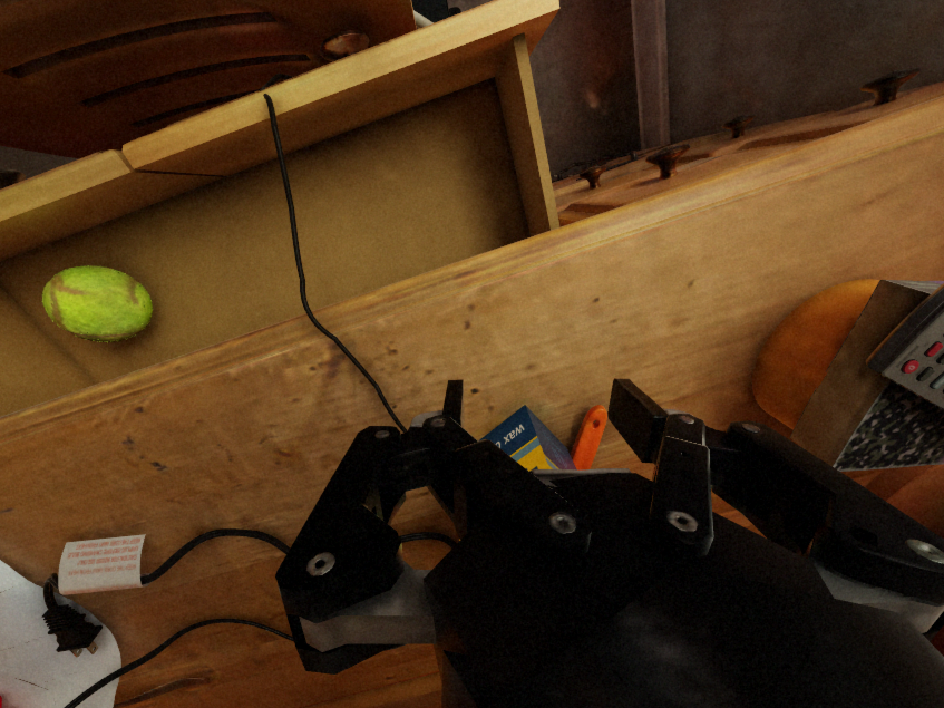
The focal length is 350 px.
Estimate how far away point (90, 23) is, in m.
0.21
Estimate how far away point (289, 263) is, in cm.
32.0
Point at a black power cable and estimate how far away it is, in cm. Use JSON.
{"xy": [119, 573], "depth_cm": 27.1}
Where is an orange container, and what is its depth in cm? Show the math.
Location: (798, 375)
Edges: (781, 321), (835, 354)
Apparent size = √((835 - 781)² + (354 - 321)²) = 63 px
True size ≈ 4.2 cm
Distance from the camera = focal length × true size / apparent size = 350 × 4.2 / 63 = 23.3 cm
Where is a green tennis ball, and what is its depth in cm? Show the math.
Location: (107, 304)
Edges: (92, 341), (102, 266)
Apparent size = √((102 - 92)² + (341 - 266)²) = 76 px
True size ≈ 6.2 cm
Distance from the camera = focal length × true size / apparent size = 350 × 6.2 / 76 = 28.6 cm
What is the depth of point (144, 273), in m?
0.31
